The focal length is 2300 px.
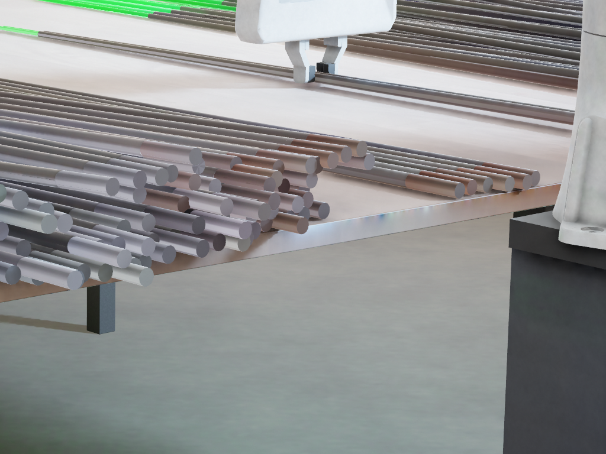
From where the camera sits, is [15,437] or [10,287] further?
[15,437]

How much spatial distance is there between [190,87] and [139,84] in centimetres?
5.4

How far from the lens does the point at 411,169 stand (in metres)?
1.853

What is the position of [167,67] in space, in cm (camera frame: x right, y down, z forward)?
(-14.5, -17.1, 246.4)

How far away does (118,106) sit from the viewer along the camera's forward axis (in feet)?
7.029

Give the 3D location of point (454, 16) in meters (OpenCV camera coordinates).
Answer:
(0.179, -0.249, 2.722)

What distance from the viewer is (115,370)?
427.9cm

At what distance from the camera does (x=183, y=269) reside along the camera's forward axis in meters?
1.618

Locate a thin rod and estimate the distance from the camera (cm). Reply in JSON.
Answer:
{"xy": [533, 113], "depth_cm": 214.9}

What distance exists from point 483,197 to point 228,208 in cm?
28.9

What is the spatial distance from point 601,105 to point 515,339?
0.621 feet

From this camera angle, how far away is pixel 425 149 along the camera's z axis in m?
2.015

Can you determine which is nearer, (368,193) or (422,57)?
(368,193)

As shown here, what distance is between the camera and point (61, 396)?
410.8 centimetres

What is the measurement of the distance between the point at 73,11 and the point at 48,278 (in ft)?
4.971

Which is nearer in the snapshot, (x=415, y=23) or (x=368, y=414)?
(x=415, y=23)

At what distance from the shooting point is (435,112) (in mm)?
2212

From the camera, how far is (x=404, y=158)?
1.902m
